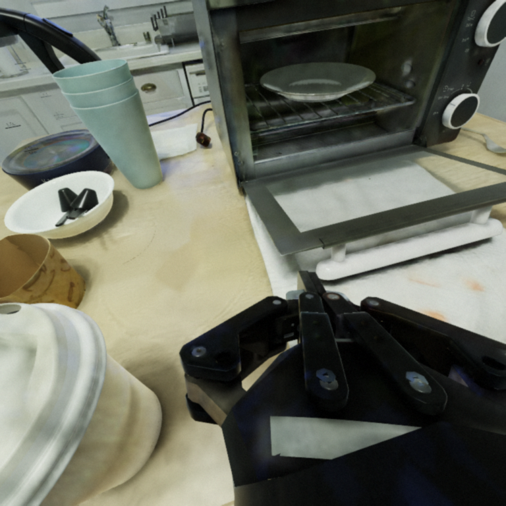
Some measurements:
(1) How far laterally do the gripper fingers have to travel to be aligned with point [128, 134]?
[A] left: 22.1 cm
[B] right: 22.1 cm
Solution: A
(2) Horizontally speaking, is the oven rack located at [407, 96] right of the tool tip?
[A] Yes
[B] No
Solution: A
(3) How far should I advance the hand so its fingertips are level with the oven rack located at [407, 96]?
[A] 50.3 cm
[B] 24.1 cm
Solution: B
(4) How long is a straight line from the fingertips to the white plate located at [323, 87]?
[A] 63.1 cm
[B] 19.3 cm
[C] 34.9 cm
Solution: C
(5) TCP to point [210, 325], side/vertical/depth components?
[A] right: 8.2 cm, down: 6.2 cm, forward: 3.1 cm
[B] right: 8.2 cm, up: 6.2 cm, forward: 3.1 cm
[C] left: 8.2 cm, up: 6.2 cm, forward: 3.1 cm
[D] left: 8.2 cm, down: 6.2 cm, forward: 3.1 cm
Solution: D
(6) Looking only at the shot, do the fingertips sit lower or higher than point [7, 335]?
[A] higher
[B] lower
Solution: A
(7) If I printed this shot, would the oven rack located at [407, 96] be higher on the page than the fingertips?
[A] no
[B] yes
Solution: B
